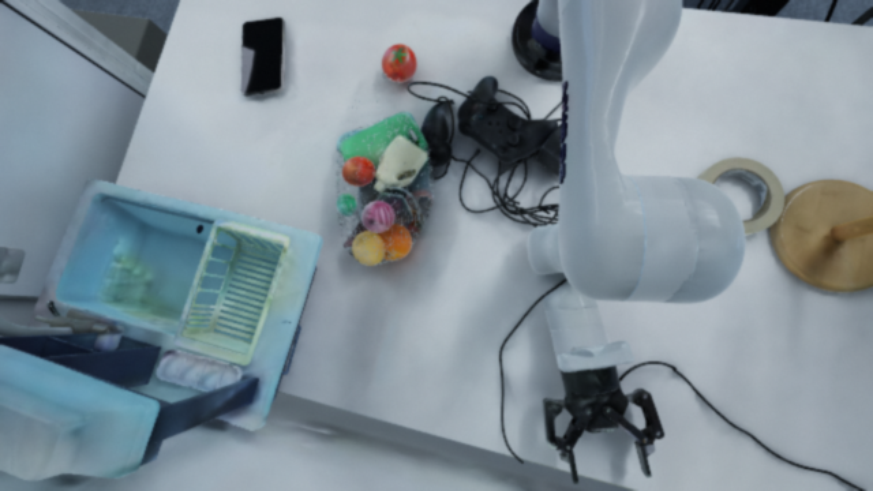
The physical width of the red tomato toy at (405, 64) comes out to 0.059 metres.
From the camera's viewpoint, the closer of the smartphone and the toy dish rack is the toy dish rack.
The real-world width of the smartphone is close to 0.085 metres.
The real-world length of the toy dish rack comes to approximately 0.188 metres.
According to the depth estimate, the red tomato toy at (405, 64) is 0.677 metres from the camera.
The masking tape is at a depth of 0.588 metres.
